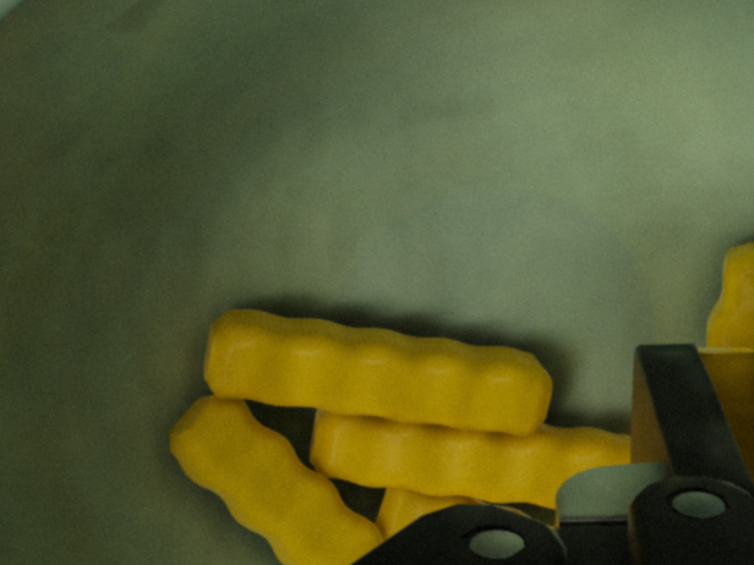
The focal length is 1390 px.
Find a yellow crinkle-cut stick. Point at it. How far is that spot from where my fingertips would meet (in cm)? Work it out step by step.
Where the fingertips would meet: at (720, 420), depth ~ 16.8 cm
Yellow crinkle-cut stick: at (203, 445), depth ~ 19.0 cm
Forward = object depth - fingertip depth = 19.0 - 16.8 = 2.2 cm
Right of the fingertips ~ -6.7 cm
Down from the fingertips ~ 0.7 cm
Total distance = sqrt(forward**2 + right**2 + down**2) = sqrt(2.2**2 + (-6.7)**2 + 0.7**2) = 7.1 cm
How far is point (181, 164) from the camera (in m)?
0.18
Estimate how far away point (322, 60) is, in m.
0.18
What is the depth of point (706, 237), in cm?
20.8
